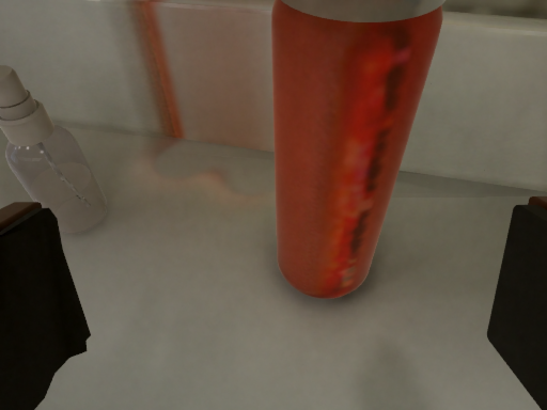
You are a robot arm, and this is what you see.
From the camera, how far is the red squeeze bottle near (342,124)? Answer in a sentence.
Answer: The range from the camera to the red squeeze bottle near (342,124) is 0.119 m.
How far is the surface at (346,155) beyond the surface at (66,346) as seen from the camera? Answer in a sentence.
Answer: The distance from the camera to the surface at (346,155) exceeds that to the surface at (66,346) by 0.063 m.
Where along the depth axis is the small clear spray bottle near (61,186), counting from the camera? Answer in a sentence.
Answer: From the lens, the small clear spray bottle near (61,186) is about 0.207 m away.
The surface at (378,89) and the surface at (141,374): which of them is farther from the lens? Answer in a sentence.
Answer: Comparing the surface at (378,89) with the surface at (141,374), the object at greater depth is the surface at (141,374).
Say the depth of the surface at (453,371). Answer in a sentence.
Answer: Measured from the camera, the surface at (453,371) is 0.180 m away.
